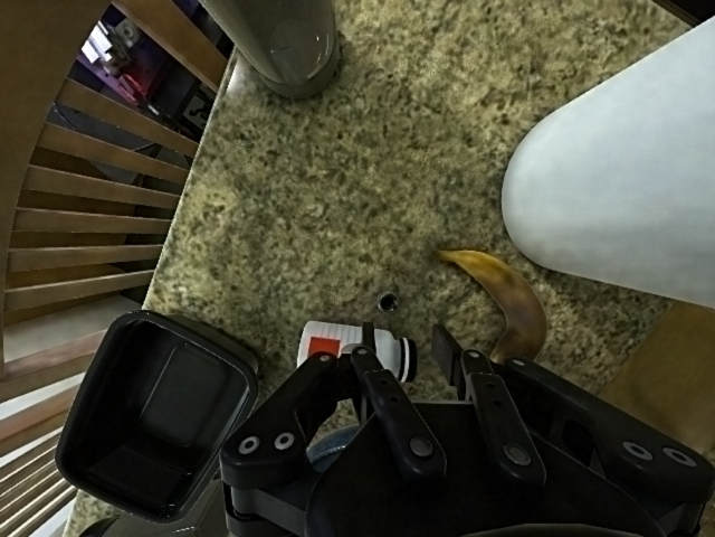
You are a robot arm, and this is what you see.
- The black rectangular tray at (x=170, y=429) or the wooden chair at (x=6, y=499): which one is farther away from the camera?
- the wooden chair
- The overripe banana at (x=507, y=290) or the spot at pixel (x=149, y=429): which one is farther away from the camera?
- the spot at pixel (x=149, y=429)
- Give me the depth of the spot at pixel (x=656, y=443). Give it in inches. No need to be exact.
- around 3 in
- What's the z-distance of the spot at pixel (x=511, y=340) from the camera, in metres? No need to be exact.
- around 0.22 m
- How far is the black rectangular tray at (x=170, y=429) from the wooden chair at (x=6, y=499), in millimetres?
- around 380 mm
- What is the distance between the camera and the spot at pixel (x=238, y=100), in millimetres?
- around 210 mm
